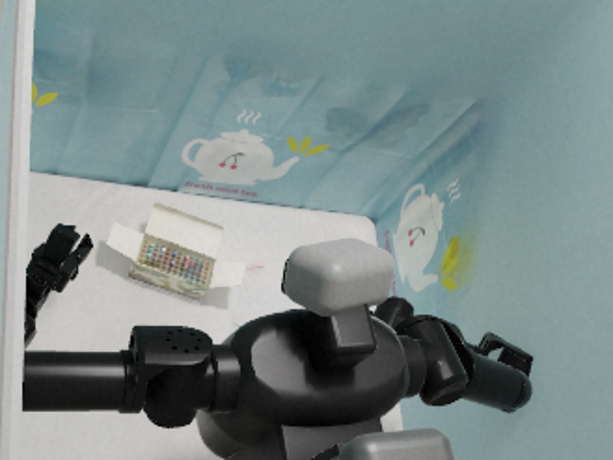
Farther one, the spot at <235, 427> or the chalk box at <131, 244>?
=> chalk box at <131, 244>
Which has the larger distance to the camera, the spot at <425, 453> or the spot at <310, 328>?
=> spot at <310, 328>
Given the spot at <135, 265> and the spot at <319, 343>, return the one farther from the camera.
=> spot at <135, 265>
